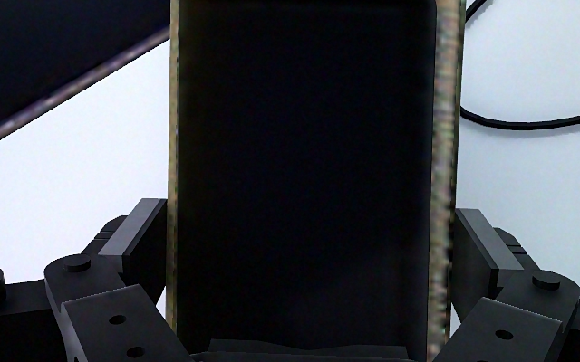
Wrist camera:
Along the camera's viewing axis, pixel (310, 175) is 143 mm out.
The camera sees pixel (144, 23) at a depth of 213 mm.
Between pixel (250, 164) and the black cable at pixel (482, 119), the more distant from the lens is the black cable at pixel (482, 119).
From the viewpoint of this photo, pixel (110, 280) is 105 mm away.
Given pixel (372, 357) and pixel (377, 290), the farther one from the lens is pixel (377, 290).
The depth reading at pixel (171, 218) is 146 mm.
